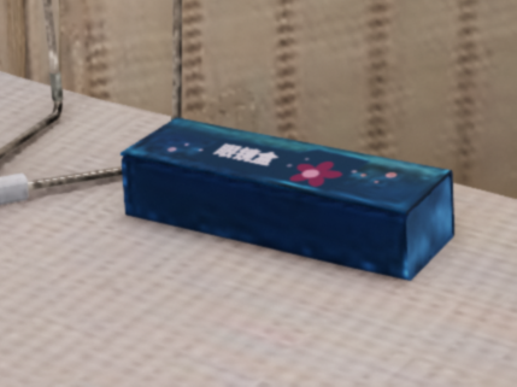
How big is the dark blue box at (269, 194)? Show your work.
Real size: about 17.7 cm
Edges: (121, 166), (454, 229)
Size in the image = sqrt((454 - 121)^2 + (229 - 166)^2) = 339 px
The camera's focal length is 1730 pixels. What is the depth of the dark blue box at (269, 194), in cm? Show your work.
Depth = focal length * real size / size in the image = 1730 * 17.7 / 339 = 90.3 cm
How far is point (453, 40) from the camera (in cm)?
111.5
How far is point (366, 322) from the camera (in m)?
0.81
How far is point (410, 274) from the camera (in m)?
0.85
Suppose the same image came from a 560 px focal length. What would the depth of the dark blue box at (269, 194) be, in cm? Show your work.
Depth = focal length * real size / size in the image = 560 * 17.7 / 339 = 29.2 cm
